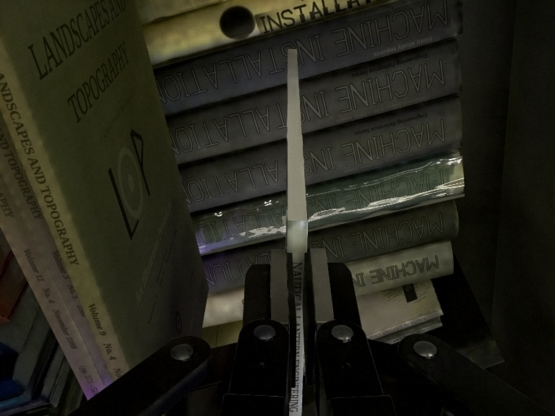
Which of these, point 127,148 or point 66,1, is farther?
point 127,148

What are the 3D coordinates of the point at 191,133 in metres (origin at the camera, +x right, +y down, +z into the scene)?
(-0.064, -0.056, 0.415)

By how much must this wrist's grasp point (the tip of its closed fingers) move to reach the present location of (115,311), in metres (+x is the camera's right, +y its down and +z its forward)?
(-0.074, 0.024, 0.061)

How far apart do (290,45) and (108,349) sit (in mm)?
238

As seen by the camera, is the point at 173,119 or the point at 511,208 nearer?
the point at 173,119

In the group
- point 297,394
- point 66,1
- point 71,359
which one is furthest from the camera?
point 71,359

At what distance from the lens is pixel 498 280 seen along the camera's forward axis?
698 millimetres

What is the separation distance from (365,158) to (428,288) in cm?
14.7

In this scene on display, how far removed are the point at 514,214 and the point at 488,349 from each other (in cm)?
21.4

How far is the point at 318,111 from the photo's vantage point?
0.406 metres

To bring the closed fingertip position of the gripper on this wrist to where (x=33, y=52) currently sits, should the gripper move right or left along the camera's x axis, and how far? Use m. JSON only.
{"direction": "left", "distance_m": 0.090}

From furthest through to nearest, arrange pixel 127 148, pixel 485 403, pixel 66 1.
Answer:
pixel 127 148 > pixel 66 1 > pixel 485 403

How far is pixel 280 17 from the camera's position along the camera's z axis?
0.372 m

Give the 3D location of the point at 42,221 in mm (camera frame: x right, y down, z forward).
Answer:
(-104, 6, 248)

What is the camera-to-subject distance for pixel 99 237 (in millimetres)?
228

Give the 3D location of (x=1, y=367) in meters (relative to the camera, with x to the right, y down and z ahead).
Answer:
(-0.268, 0.155, 0.541)

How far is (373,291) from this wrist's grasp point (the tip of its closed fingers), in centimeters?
34.6

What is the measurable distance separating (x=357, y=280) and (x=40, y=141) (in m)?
0.350

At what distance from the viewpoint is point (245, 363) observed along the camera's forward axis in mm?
121

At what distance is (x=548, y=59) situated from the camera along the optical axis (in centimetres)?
48.0

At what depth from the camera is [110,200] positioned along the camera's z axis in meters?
0.245

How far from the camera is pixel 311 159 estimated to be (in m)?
0.422

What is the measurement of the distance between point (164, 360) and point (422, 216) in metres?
0.366

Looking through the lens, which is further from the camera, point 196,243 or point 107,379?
point 196,243

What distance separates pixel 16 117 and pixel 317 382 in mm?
129

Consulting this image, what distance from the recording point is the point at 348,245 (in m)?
0.467

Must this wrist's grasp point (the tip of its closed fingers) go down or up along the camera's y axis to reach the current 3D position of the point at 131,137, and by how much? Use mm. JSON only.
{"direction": "up", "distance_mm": 56}
